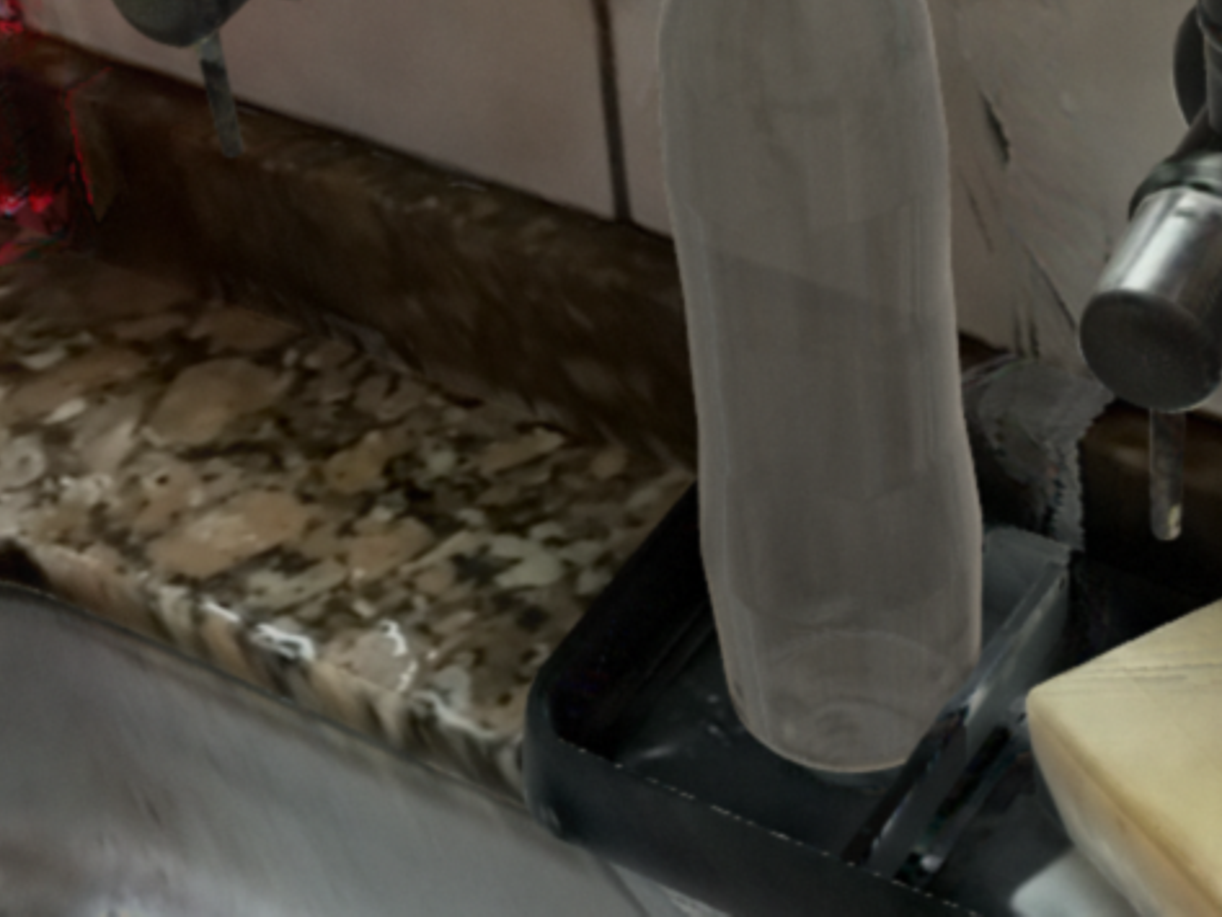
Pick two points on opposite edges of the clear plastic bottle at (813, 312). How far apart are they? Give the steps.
Physical size ≈ 5.2 cm
Opposite edges: (687, 325), (952, 298)
Apparent size = √((952 − 687)² + (325 − 298)²) = 266 px
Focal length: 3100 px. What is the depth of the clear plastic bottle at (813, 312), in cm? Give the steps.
Depth = focal length × physical size ÷ apparent size = 3100 × 5.2 ÷ 266 = 60.6 cm
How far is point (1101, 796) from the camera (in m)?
0.615
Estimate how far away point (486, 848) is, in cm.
71.0
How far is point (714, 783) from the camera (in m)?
0.661
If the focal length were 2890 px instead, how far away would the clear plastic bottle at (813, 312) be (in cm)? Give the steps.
Depth = focal length × physical size ÷ apparent size = 2890 × 5.2 ÷ 266 = 56.5 cm
